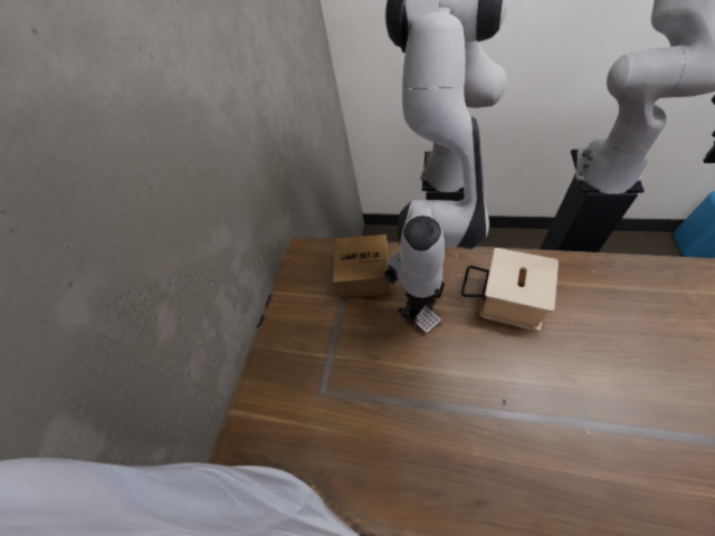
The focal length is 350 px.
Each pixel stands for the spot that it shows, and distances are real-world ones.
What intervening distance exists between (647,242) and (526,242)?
0.629m

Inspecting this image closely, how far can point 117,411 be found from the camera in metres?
0.562

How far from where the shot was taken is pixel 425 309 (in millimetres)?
926

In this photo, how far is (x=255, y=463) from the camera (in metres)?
0.789

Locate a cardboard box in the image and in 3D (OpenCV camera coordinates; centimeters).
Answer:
[364, 268], at (2.0, 0.2, 94.5)

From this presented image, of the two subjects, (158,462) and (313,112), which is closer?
(158,462)

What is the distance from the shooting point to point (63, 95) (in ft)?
1.489

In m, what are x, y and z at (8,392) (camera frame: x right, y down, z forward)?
(-0.416, 0.149, 0.415)

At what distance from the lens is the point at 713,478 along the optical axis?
66.2cm

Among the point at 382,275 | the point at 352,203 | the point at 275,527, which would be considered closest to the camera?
the point at 275,527

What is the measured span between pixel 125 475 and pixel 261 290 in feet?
1.956

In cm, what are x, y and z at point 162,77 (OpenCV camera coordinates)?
(-34.2, -33.4, 61.0)

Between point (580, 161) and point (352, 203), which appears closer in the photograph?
point (580, 161)

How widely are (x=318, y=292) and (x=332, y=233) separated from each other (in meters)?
0.648

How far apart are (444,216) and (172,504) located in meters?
0.639

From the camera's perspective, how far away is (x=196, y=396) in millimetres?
749

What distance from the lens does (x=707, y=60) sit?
2.572ft

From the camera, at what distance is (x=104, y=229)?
0.521m

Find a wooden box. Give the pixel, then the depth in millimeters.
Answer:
(539,280), 825 millimeters
